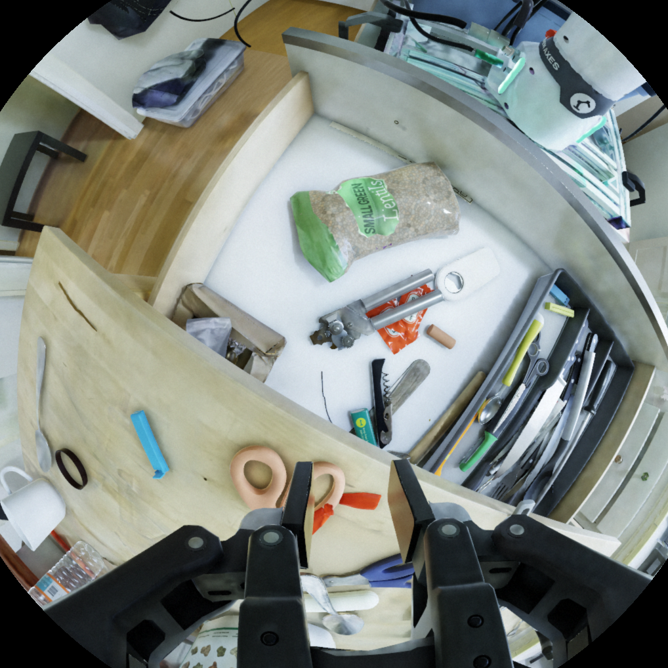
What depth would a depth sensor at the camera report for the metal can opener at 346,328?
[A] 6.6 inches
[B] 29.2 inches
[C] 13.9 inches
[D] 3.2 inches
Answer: C
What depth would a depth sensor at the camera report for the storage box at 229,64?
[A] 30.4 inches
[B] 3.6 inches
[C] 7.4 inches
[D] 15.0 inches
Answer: A
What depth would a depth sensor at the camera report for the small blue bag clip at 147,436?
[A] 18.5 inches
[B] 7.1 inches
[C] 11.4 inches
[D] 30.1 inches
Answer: B
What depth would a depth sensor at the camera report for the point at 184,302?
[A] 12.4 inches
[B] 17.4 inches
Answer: A
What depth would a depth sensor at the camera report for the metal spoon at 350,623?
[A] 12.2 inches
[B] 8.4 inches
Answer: B
